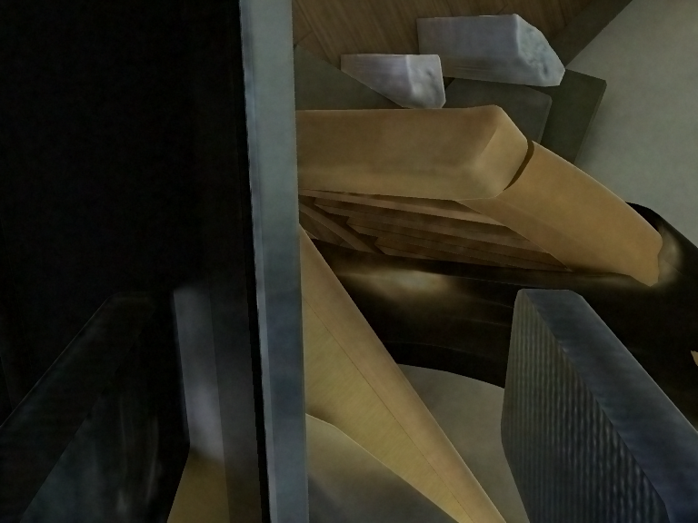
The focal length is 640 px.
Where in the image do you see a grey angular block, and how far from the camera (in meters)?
(497, 39), 1.129 meters

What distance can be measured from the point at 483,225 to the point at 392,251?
0.658 feet

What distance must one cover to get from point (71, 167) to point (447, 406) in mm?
874

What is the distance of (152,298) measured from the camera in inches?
2.70

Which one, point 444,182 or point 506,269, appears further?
point 506,269

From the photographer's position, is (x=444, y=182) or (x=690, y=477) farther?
(x=444, y=182)

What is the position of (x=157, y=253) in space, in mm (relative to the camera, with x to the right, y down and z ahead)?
(-22, -1, 75)

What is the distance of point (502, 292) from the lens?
48.4cm

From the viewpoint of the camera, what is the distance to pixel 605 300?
16.50 inches

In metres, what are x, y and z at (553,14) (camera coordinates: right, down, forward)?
(0.483, -0.583, 1.504)

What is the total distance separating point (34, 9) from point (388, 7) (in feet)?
4.020

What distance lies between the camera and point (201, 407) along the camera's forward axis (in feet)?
0.237

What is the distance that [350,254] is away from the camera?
0.545 metres

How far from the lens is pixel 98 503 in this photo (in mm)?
50

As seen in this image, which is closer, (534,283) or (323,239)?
(534,283)

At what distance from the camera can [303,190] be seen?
0.539 m

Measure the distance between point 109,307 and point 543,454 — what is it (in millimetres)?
46

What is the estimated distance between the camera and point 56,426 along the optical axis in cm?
4.7
